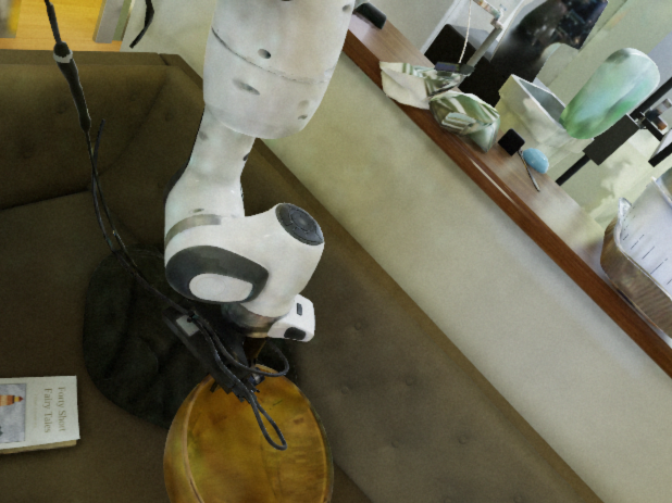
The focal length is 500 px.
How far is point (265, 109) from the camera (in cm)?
42.4
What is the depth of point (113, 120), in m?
1.08
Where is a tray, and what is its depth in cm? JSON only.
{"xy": [614, 266], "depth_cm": 87.1}
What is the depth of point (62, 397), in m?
0.84
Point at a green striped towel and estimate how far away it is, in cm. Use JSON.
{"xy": [423, 91], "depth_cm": 92.5}
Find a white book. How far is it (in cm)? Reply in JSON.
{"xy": [13, 419], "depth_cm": 77.5}
